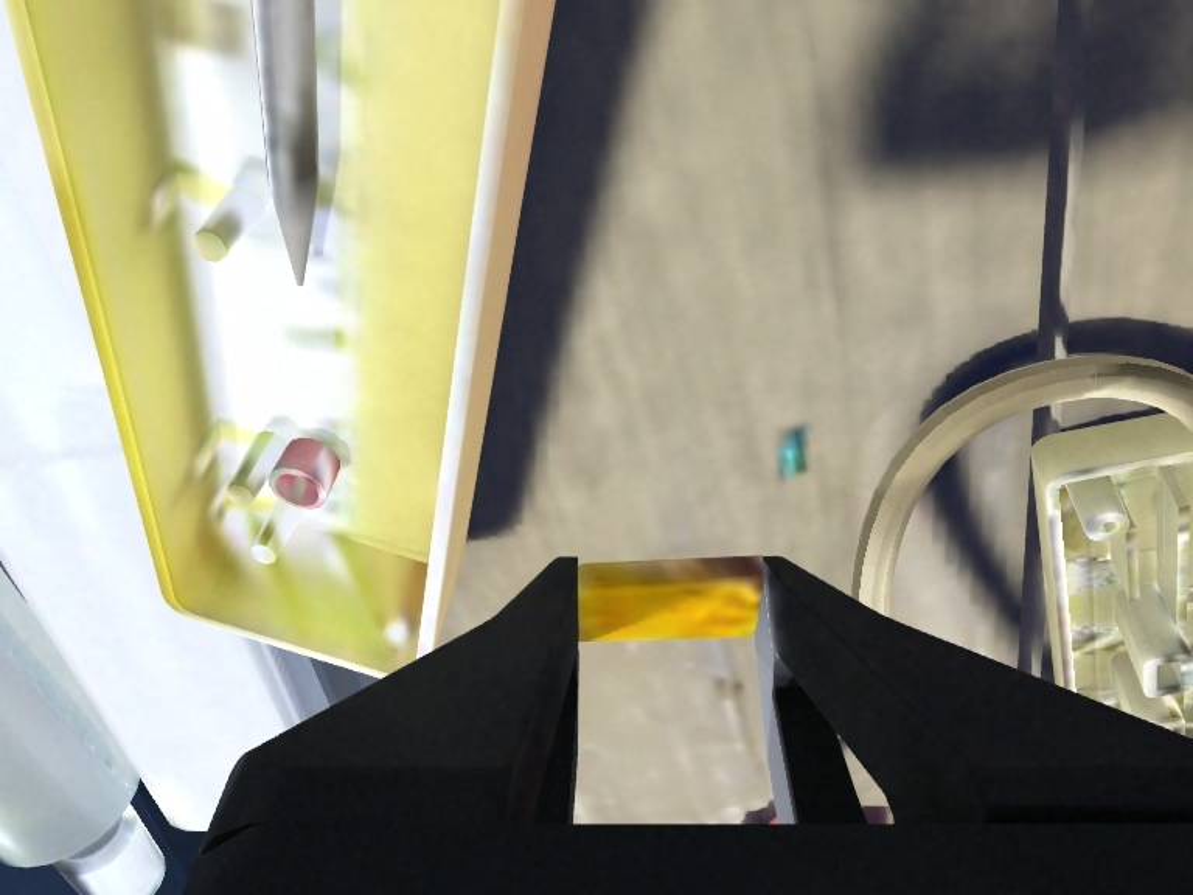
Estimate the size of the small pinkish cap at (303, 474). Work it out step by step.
Physical span ≈ 1.4 cm
Edges: (289, 504), (321, 441)
Span in pixels = √((321 − 289)² + (504 − 441)²) = 71 px
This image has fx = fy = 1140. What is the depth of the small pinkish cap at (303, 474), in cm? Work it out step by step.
Distance = focal length × physical span / span in pixels = 1140 × 1.4 / 71 = 22.5 cm
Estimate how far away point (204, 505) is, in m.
0.224
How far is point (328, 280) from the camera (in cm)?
18.7
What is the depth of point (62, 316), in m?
0.236
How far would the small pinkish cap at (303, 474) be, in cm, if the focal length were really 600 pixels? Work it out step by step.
Distance = focal length × physical span / span in pixels = 600 × 1.4 / 71 = 11.8 cm
